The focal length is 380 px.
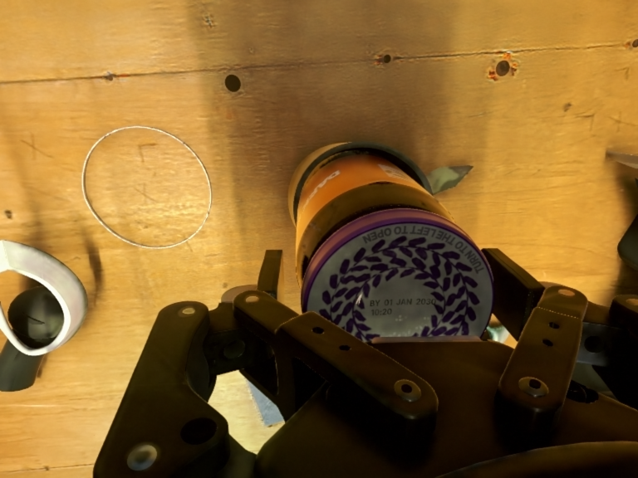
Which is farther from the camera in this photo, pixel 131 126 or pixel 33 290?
pixel 33 290

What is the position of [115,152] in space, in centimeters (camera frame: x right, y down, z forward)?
(-12.4, -5.3, 23.1)

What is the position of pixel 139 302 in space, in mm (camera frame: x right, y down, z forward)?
(-129, 45, 270)

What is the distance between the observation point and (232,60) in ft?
0.705

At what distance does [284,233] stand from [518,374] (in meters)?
0.190

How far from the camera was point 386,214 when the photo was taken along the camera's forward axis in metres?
0.120

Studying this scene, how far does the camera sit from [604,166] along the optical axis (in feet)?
0.811

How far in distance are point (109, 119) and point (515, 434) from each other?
9.73 inches

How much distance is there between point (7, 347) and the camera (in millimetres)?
253

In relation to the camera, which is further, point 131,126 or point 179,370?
point 131,126

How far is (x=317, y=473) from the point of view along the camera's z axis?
6.5 centimetres

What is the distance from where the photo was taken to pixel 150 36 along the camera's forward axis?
0.686ft

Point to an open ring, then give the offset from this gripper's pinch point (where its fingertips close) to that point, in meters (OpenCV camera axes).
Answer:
[444,181], offset (0.051, -0.044, 0.058)

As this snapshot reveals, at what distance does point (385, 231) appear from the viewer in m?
0.116

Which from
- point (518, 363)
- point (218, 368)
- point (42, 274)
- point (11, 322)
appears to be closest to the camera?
point (518, 363)

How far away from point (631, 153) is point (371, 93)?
0.576 feet

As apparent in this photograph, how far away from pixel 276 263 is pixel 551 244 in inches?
8.59

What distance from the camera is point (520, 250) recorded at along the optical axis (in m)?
0.267
